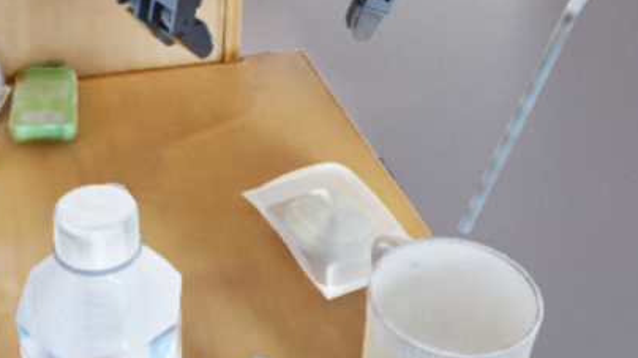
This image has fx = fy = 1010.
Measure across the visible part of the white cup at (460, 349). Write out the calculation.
Actual size ~ 8.1 cm
Edges: (364, 340), (528, 356)
Size in the image = sqrt((528 - 364)**2 + (356 - 340)**2) = 165 px
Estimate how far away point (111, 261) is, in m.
0.35
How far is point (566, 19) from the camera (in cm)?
43.9
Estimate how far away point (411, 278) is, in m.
0.55
